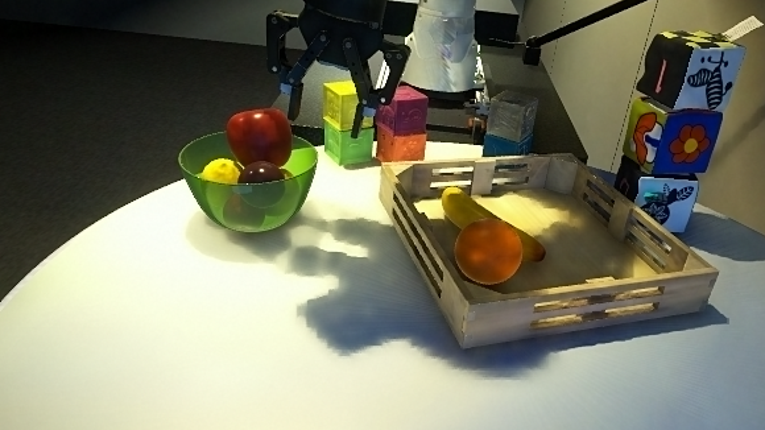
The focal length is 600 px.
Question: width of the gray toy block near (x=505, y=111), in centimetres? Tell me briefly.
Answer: Probably around 7.0 cm.

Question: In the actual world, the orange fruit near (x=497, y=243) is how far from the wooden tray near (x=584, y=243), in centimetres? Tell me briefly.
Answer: roughly 18.4 cm

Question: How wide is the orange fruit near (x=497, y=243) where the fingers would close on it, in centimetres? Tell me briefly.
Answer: Roughly 6.8 cm.

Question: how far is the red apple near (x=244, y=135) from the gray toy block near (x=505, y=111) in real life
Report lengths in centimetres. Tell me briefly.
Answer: Straight line: 37.4 cm.

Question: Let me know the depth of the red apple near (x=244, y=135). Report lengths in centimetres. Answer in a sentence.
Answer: I'd estimate 67.9 cm.

